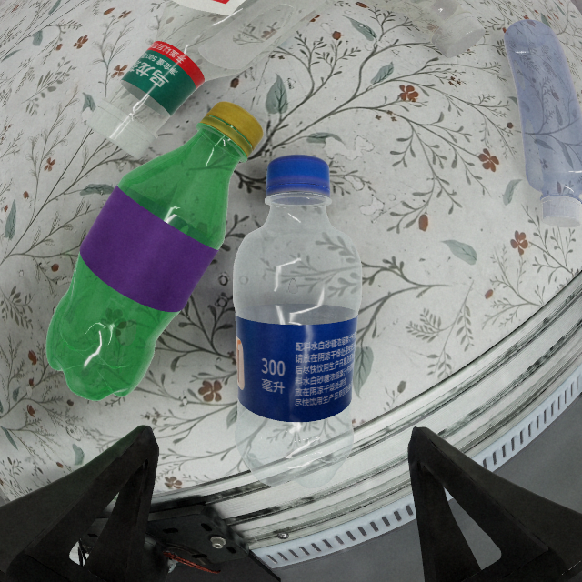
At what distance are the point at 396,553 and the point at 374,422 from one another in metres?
0.172

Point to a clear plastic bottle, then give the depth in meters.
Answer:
[304,255], 0.106 meters

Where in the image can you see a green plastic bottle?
(153, 223)

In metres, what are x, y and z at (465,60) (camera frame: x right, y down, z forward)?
(0.139, -0.183, 0.151)

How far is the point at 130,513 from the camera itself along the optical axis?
0.067 meters

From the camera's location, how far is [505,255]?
0.166 metres

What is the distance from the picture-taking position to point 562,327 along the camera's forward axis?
6.83 inches

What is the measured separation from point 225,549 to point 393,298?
234 mm

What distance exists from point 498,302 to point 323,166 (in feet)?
0.506

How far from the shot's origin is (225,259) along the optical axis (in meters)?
0.162

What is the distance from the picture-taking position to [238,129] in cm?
11.4

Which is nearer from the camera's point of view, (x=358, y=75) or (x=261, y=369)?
(x=261, y=369)

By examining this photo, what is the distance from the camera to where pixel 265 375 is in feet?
0.369

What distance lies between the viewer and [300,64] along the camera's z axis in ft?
0.494

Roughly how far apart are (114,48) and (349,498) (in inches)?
15.70

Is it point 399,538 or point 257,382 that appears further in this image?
point 399,538

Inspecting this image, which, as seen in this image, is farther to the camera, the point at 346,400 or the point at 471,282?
the point at 471,282

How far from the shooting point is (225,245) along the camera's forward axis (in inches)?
6.34

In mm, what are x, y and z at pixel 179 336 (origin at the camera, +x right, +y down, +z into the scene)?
(-67, 27, 165)
